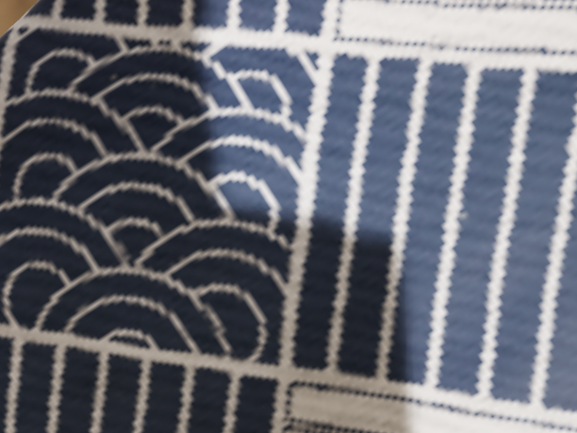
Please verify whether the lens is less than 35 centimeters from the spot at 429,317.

yes

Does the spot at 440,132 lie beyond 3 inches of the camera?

yes

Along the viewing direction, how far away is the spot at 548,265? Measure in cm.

13.6 centimeters

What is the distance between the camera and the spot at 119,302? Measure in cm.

15.0 centimeters

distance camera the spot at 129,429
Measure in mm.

155 millimeters

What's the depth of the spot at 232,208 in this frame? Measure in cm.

14.6 centimeters

